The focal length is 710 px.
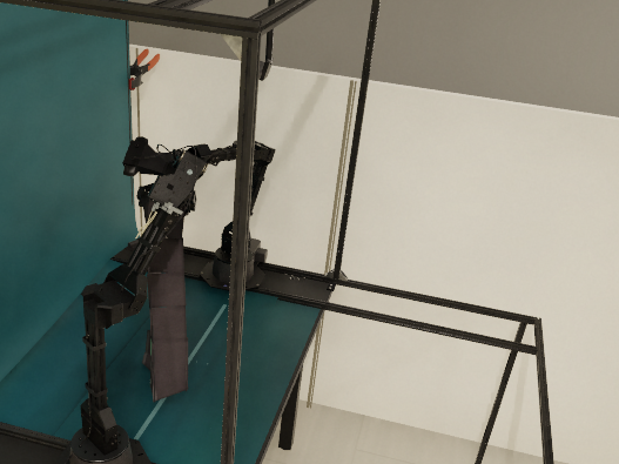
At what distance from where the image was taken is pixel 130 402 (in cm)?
173.9

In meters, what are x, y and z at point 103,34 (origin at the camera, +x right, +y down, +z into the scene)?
(-0.589, -0.557, 2.063)

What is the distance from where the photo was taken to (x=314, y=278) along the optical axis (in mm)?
2395

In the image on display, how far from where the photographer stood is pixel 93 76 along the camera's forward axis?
204.2 cm

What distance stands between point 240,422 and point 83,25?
44.92 inches

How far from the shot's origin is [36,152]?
1.817m

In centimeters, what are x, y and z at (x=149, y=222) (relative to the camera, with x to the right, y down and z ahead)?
(-31.1, -1.7, 136.5)

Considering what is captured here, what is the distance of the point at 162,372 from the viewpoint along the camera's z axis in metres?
1.617

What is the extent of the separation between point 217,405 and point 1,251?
661 millimetres

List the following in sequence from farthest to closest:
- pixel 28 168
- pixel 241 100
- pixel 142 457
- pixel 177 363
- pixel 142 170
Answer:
pixel 28 168, pixel 177 363, pixel 142 457, pixel 142 170, pixel 241 100

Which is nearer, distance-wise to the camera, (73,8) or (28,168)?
(73,8)

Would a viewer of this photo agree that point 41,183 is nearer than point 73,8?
No

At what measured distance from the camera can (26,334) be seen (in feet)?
6.140

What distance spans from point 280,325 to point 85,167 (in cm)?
74.3

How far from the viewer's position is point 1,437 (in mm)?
1579

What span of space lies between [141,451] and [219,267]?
31.84 inches

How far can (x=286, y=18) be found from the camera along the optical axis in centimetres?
102.8

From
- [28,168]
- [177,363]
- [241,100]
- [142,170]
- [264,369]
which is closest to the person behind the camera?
[241,100]

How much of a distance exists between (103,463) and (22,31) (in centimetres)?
101.5

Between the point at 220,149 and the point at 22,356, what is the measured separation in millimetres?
805

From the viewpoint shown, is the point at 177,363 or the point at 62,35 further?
the point at 62,35

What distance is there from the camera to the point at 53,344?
1920mm

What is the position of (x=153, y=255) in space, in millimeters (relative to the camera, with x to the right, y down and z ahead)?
(-305, 46, 1361)
